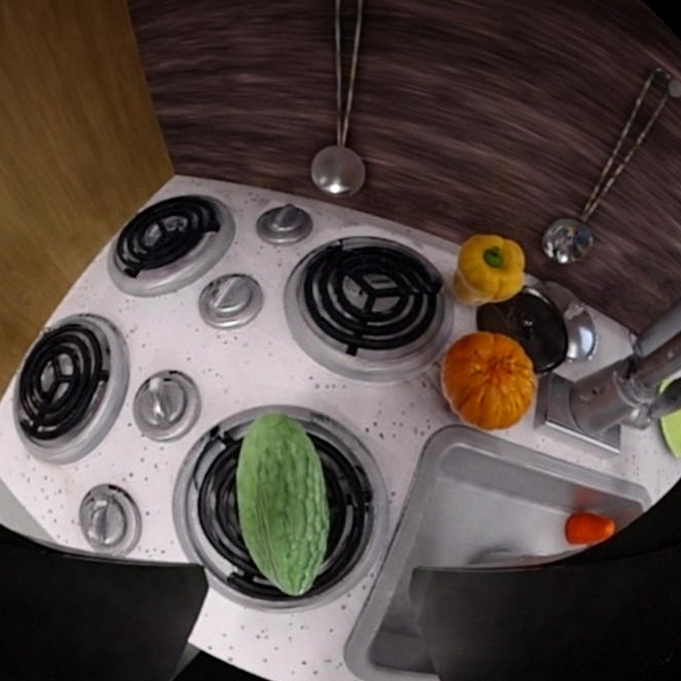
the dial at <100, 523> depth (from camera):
14.3 centimetres
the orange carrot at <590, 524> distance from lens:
19.9 centimetres
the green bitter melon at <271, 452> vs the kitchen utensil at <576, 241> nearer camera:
The green bitter melon
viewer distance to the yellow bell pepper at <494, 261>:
19.5 centimetres
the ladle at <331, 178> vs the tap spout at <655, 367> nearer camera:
The tap spout
